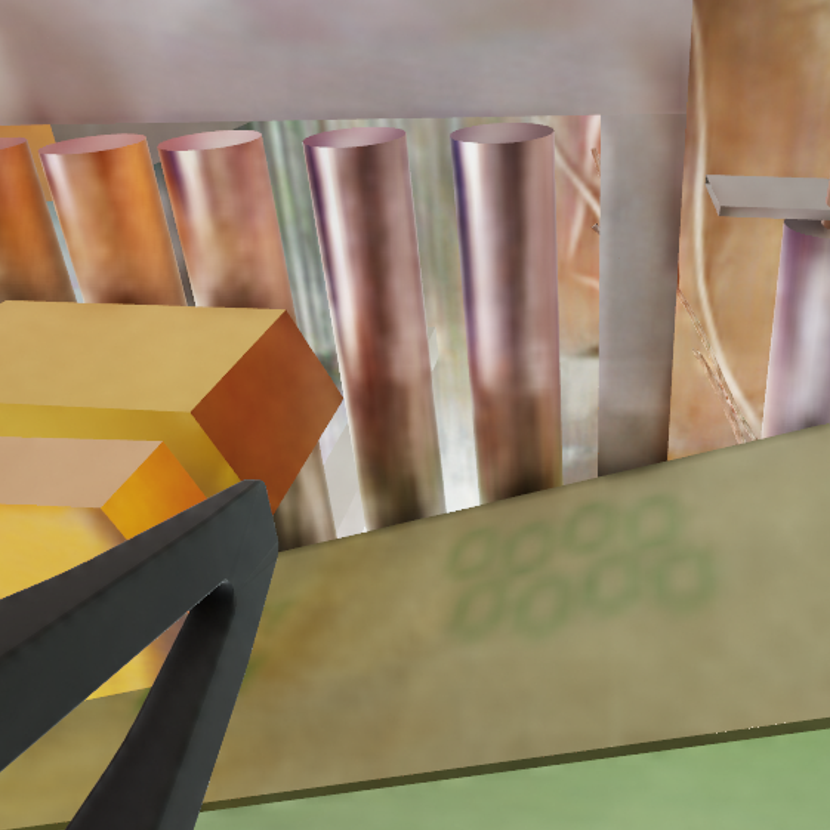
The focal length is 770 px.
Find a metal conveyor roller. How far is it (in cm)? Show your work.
Pixel: (395, 429)
Endpoints: (334, 333), (426, 318)
Span in the image = √((426 − 334)² + (333 − 318)²) = 93 px
Physical span ≈ 2.7 cm
Distance from the camera = focal length × physical span / span in the image = 770 × 2.7 / 93 = 22.4 cm
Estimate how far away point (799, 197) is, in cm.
20.7
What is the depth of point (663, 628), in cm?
16.7
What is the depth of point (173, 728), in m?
0.094
